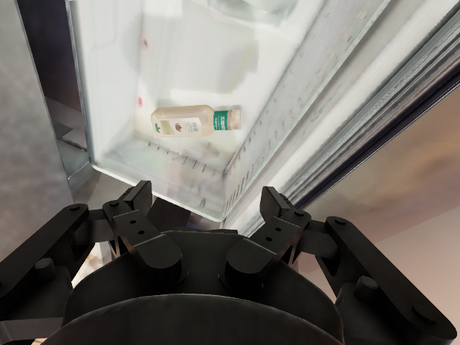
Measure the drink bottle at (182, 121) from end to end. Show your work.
True span: about 17.4 cm
Endpoints: (151, 121), (230, 121)
Apparent span = 230 - 151 = 79 px
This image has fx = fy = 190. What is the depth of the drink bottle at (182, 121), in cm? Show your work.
Distance = focal length * true span / apparent span = 190 * 17.4 / 79 = 41.8 cm
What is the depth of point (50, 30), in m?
0.46
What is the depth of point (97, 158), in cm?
45.1
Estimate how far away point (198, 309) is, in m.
0.03
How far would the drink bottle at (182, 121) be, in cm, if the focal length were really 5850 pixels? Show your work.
Distance = focal length * true span / apparent span = 5850 * 17.4 / 79 = 1288.5 cm
